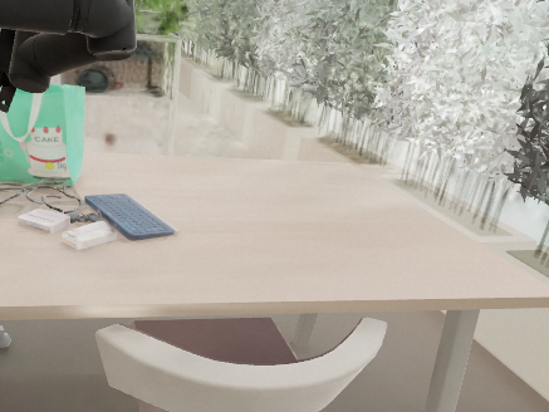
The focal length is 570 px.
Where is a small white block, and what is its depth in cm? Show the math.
Position in the image: (97, 234)
Opposite edges: (65, 242), (111, 229)
Apparent span = √((111 − 65)² + (242 − 229)²) = 48 px
True span ≈ 11.2 cm
Depth = focal length × true span ÷ apparent span = 570 × 11.2 ÷ 48 = 133.0 cm
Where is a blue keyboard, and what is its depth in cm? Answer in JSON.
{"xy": [118, 214], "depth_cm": 139.0}
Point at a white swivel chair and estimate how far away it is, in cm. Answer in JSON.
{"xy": [184, 382], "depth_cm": 96.6}
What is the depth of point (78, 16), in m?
0.785
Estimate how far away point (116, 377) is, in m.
1.097
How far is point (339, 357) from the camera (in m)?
1.045
